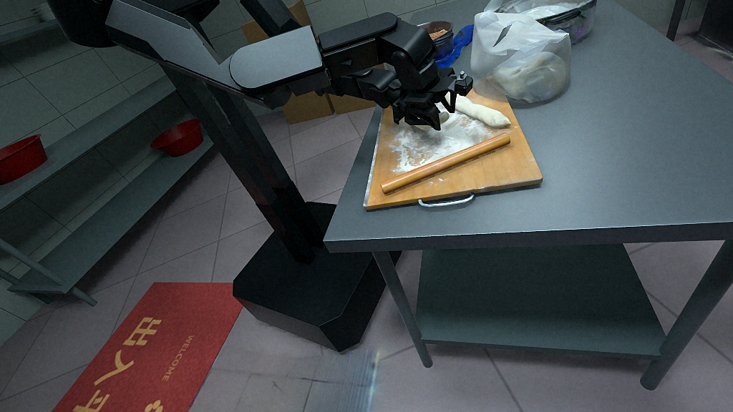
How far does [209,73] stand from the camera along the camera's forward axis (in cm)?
58.7

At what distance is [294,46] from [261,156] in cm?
62.4

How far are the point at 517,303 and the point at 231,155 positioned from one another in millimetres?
1037

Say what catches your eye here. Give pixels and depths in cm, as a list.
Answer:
- translucent plastic bag (512,62): 70.9 cm
- long cream dough rope (468,107): 78.8 cm
- wooden rolling pin (391,184): 65.6 cm

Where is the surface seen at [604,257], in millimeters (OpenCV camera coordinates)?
(780, 168, 1039)

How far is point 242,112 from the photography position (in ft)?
3.359

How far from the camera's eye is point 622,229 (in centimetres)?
47.7

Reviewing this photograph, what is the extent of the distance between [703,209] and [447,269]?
0.789 metres

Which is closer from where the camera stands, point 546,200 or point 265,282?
point 546,200

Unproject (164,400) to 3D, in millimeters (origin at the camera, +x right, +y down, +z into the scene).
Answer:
(-873, 842, 1375)

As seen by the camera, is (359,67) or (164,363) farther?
(164,363)

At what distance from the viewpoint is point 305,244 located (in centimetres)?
133.0

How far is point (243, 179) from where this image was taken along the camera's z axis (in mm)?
1103

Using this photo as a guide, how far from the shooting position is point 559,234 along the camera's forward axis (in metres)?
0.509

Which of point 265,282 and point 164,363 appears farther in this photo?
point 164,363

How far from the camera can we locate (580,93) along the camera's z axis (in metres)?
0.760

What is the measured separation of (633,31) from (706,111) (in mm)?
465

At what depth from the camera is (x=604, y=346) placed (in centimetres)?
85.7
